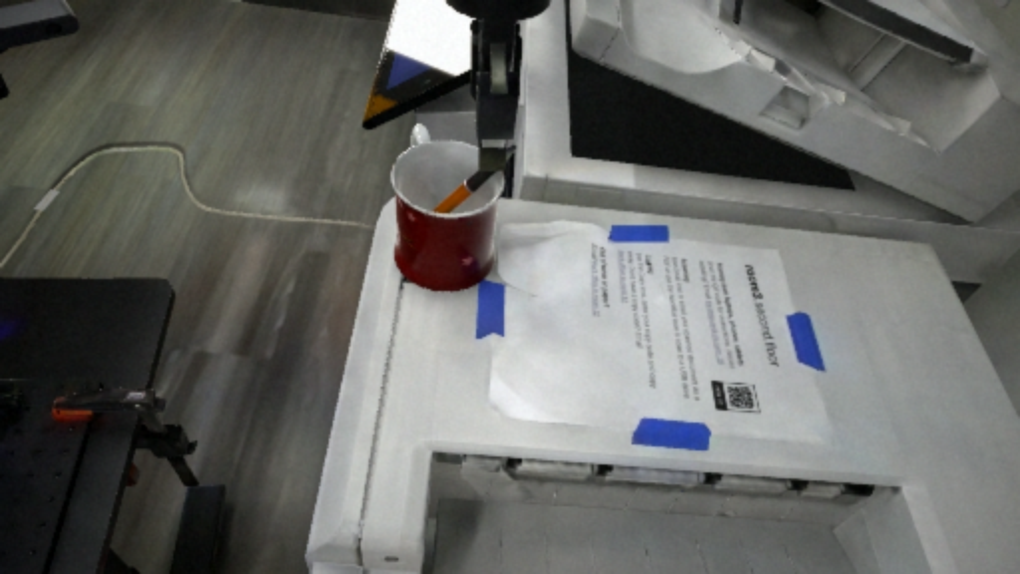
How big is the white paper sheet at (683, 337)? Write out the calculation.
Physical size ~ 30.3 cm
Endpoints: (476, 325), (818, 346)
Apparent size = sqrt((818 - 476)**2 + (346 - 325)**2) = 343 px
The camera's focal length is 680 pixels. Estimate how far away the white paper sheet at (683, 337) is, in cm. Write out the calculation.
Depth = focal length * physical size / apparent size = 680 * 30.3 / 343 = 60.1 cm
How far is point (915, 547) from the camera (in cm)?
51.1
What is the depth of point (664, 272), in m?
0.64
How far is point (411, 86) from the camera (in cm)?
78.7
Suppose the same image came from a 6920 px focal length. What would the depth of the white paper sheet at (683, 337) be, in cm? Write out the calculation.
Depth = focal length * physical size / apparent size = 6920 * 30.3 / 343 = 611.3 cm
